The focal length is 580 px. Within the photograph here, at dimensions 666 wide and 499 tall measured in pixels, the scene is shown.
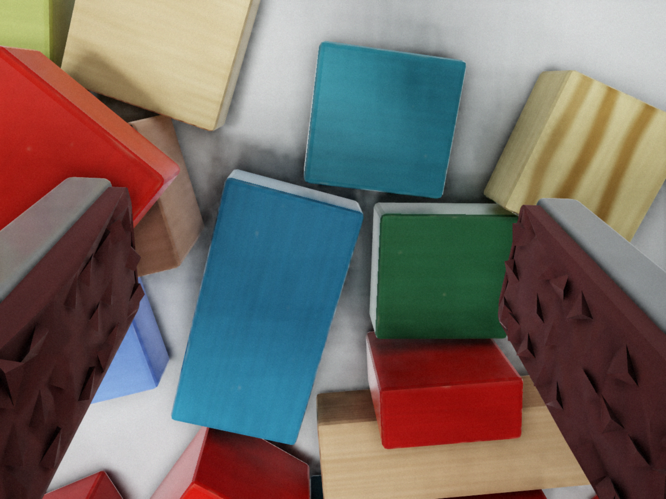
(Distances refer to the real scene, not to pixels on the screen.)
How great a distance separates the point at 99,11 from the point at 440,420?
0.102 metres

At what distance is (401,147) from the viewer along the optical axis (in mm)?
116

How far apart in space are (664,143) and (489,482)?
3.38 inches

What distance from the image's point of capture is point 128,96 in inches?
4.32

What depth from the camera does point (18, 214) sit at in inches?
3.42

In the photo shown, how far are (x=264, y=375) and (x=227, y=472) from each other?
0.023 meters

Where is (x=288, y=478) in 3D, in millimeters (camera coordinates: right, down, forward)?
(-11, 56, 140)

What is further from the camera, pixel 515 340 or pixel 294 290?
pixel 294 290

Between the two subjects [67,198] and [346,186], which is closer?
[67,198]

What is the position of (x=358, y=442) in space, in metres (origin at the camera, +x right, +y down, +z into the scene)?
(0.006, 0.045, 0.134)

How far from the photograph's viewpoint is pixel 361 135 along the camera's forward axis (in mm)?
115

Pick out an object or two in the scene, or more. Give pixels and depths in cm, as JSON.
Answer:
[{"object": "teal square block", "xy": [399, 125], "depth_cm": 11.5}]

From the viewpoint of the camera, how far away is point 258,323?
12.5cm

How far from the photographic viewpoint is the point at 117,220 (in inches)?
2.53

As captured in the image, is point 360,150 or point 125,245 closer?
point 125,245

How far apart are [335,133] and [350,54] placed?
0.050 feet

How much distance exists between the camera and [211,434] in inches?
5.38

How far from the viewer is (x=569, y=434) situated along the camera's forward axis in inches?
2.18
